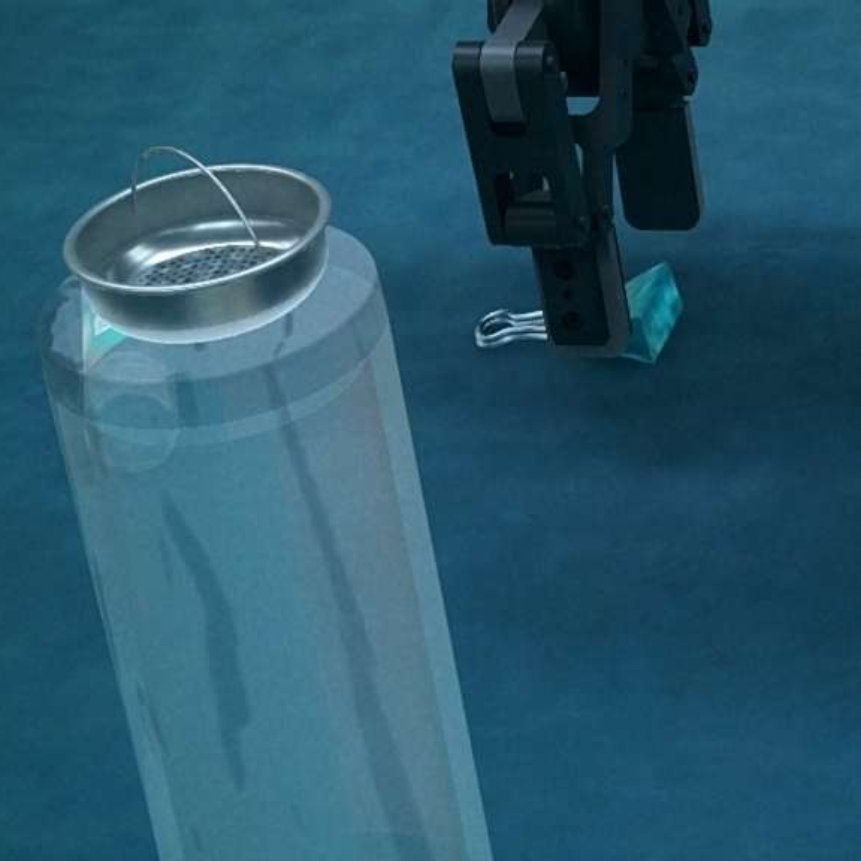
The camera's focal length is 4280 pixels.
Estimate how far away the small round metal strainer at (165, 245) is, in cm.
85.6
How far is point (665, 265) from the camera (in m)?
1.190
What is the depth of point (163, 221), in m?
0.834
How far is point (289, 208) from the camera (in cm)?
82.9
